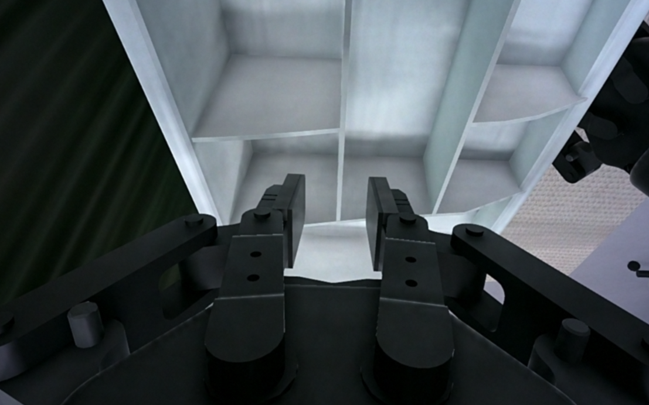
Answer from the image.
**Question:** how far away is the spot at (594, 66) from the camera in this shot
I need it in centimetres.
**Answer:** 13.4

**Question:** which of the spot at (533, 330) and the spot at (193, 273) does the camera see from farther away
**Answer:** spot at (193, 273)

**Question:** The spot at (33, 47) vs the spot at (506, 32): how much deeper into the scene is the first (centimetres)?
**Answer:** 45.4

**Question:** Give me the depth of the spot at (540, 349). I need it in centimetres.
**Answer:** 7.9

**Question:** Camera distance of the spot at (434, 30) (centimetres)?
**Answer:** 14.6

